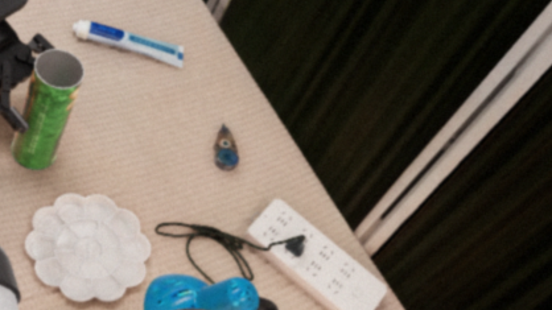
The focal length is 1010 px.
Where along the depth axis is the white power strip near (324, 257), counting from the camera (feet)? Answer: Approximately 5.1 feet.
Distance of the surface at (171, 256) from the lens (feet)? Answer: Approximately 4.9 feet.
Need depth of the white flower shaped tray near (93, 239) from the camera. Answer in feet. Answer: Approximately 4.8 feet.
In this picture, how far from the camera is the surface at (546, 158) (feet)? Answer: Approximately 5.0 feet.
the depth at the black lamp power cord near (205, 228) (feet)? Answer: Approximately 5.1 feet.
